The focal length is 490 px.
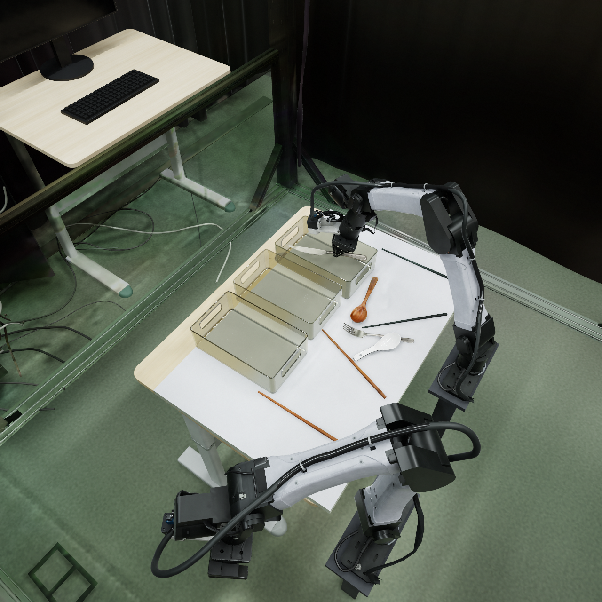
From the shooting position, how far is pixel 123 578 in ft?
4.958

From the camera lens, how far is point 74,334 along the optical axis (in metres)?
2.076

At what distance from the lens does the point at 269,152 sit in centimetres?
285.2

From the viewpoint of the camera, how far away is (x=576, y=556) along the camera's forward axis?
5.043 feet

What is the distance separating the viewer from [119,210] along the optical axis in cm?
255.3

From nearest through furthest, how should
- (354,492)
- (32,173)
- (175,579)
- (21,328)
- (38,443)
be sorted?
1. (175,579)
2. (354,492)
3. (38,443)
4. (32,173)
5. (21,328)

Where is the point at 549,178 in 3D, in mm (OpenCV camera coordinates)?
(1062, -524, 2104)

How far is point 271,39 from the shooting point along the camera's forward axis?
203.9 centimetres

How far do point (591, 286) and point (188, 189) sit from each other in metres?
2.012

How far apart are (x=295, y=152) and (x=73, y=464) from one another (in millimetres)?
1693

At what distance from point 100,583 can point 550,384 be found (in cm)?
171.6

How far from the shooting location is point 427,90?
217.0cm

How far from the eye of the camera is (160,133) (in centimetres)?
172.1

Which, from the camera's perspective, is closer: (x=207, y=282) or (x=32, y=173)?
(x=32, y=173)

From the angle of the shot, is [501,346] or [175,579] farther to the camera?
[501,346]

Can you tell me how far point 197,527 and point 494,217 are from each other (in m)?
2.128

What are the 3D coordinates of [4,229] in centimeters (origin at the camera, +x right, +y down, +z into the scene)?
(-84.9, -20.5, 140.9)
